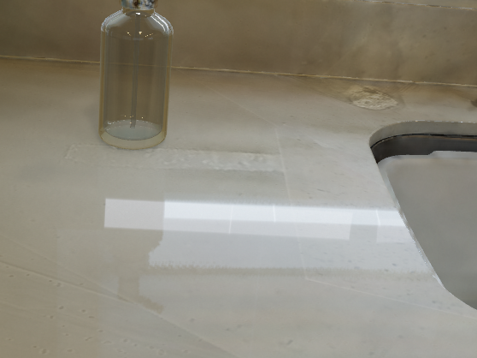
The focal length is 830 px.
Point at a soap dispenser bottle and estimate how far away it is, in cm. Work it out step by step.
Pixel: (144, 34)
Edge pixels: (130, 149), (138, 10)
Size in pixels = sqrt((138 - 130)^2 + (149 - 10)^2) = 139 px
True size ≈ 13.5 cm
Depth = focal length * true size / size in pixels = 830 * 13.5 / 139 = 80.6 cm
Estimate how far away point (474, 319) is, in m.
0.60
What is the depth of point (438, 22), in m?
1.05
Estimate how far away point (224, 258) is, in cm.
64.4
